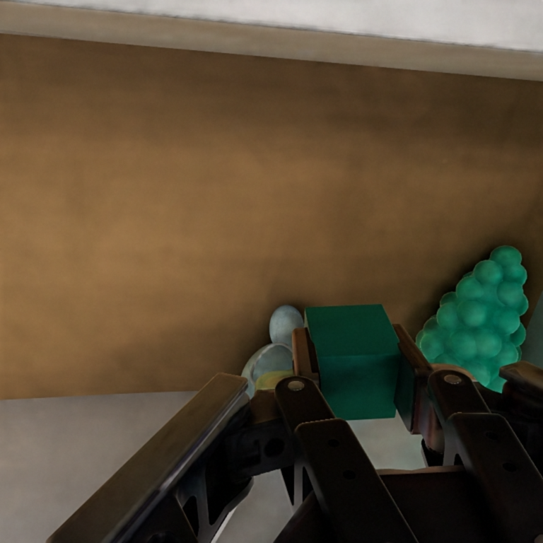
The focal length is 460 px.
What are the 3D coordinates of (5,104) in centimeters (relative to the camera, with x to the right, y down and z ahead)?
(-9.0, -5.6, 15.5)

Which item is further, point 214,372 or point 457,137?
point 214,372

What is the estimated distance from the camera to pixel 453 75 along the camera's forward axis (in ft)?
0.527

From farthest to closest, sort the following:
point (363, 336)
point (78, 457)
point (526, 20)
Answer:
point (78, 457), point (363, 336), point (526, 20)

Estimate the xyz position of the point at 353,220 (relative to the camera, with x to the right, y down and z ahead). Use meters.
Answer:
(0.034, -0.021, 0.190)

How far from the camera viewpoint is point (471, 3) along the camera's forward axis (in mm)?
93

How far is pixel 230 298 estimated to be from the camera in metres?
0.205

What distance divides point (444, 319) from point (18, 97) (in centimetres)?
18.2

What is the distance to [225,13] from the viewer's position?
3.51 inches

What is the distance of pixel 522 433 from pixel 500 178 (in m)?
0.106

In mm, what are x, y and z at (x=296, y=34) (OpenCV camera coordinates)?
(5, -51, 98)

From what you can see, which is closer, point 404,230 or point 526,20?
point 526,20

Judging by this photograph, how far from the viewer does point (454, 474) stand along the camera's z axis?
0.311 ft

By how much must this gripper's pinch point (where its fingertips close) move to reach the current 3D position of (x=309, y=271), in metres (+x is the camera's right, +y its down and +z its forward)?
(-0.011, -0.028, 0.030)

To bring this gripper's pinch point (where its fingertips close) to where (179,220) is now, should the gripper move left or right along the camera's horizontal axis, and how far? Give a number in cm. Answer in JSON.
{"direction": "left", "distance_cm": 6.4}

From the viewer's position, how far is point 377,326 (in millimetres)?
159

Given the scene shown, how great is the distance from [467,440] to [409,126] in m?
0.116

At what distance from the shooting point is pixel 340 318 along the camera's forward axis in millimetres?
164

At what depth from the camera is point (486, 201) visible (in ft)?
0.617

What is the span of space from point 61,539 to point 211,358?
0.146m

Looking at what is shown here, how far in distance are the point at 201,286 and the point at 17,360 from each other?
9.0cm

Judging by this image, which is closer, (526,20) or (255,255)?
(526,20)

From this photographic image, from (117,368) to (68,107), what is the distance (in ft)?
0.384

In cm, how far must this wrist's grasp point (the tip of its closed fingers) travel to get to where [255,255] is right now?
5.4

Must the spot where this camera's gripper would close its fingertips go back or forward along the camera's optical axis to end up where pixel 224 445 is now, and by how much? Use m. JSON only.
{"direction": "back", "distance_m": 0.056}

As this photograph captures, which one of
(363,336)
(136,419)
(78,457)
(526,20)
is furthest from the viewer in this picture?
(136,419)

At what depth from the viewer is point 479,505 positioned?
87 millimetres
